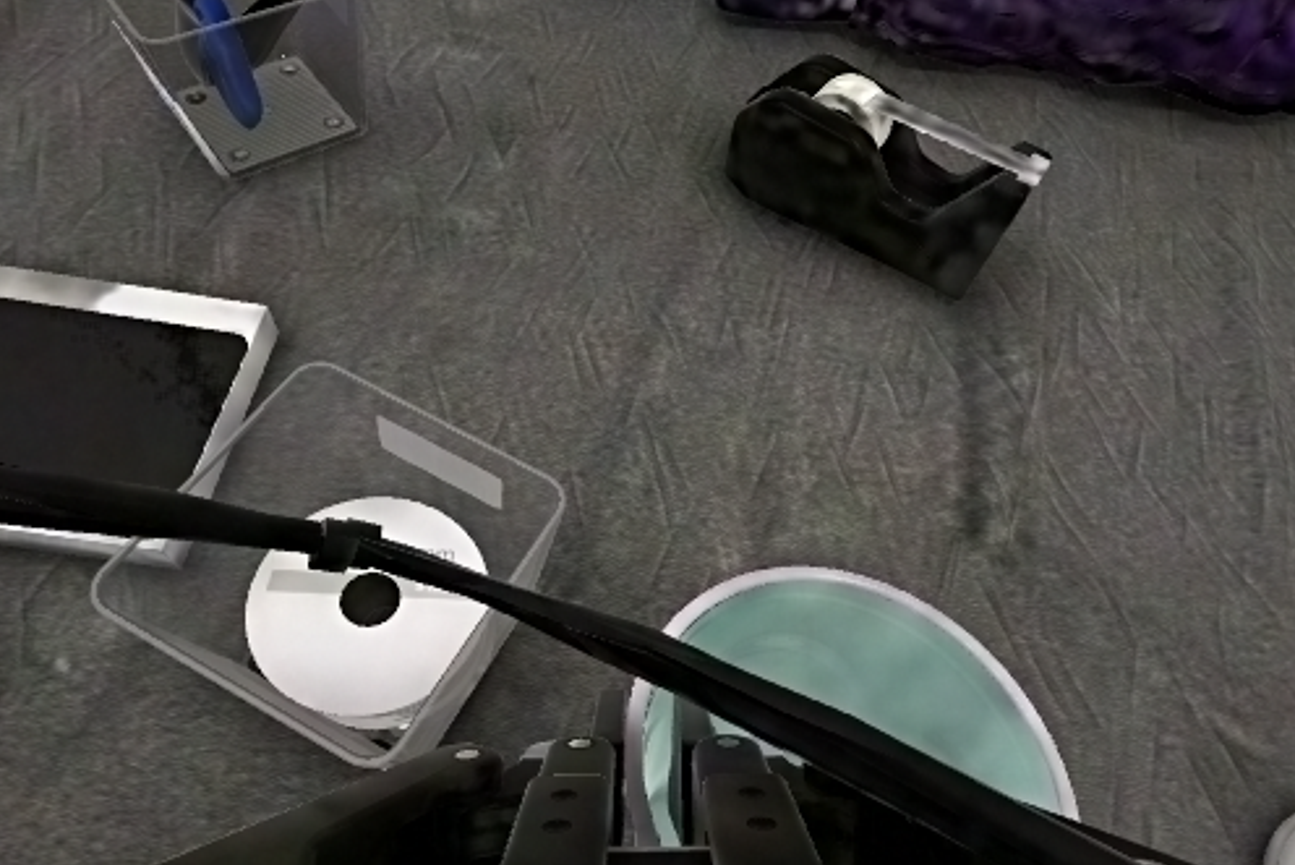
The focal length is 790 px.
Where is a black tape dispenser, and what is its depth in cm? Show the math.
Location: (844, 179)
Edges: (746, 103), (1007, 228)
Apparent size = √((1007 - 746)² + (228 - 103)²) = 289 px
Physical size ≈ 14.0 cm
Distance from the camera = focal length × physical size / apparent size = 790 × 14.0 / 289 = 38.3 cm
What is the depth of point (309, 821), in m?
0.108
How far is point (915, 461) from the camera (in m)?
0.373
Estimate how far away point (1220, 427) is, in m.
0.400
